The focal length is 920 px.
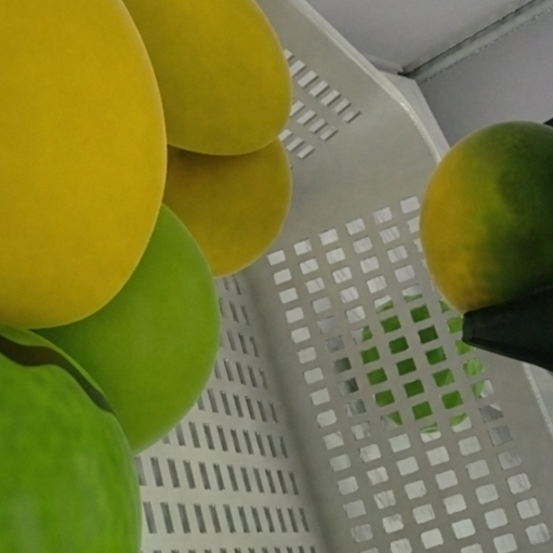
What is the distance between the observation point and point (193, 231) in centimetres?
31.1

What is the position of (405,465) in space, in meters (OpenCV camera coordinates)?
(0.073, 0.108, 0.531)

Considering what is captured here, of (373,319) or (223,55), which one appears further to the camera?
(373,319)

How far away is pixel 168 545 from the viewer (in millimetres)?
300

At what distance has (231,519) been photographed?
340mm

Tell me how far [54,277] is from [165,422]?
0.07 meters

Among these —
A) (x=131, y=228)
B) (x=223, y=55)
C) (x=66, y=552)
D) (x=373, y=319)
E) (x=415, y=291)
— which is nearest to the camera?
(x=66, y=552)

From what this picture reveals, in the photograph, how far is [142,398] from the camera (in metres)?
0.21

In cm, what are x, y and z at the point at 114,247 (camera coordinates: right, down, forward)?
(-3.0, -0.5, 17.0)

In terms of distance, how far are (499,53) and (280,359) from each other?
851 mm

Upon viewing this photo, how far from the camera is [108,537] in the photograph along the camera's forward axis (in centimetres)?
15.6

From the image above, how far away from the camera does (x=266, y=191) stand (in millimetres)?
319

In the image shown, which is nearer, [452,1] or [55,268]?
[55,268]

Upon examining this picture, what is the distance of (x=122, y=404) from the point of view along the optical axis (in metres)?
0.21

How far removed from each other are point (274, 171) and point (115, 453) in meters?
0.17

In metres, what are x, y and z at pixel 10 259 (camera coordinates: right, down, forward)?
(-0.046, -0.003, 0.156)

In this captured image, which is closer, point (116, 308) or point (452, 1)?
point (116, 308)

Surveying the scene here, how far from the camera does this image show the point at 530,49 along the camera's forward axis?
1.15 meters

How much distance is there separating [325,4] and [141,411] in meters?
0.61

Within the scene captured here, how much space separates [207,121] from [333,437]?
23.7cm

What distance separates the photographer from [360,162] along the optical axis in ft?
1.44

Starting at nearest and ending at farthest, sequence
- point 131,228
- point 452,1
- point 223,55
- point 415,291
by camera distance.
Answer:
point 131,228 → point 223,55 → point 415,291 → point 452,1

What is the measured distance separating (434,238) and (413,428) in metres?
0.12
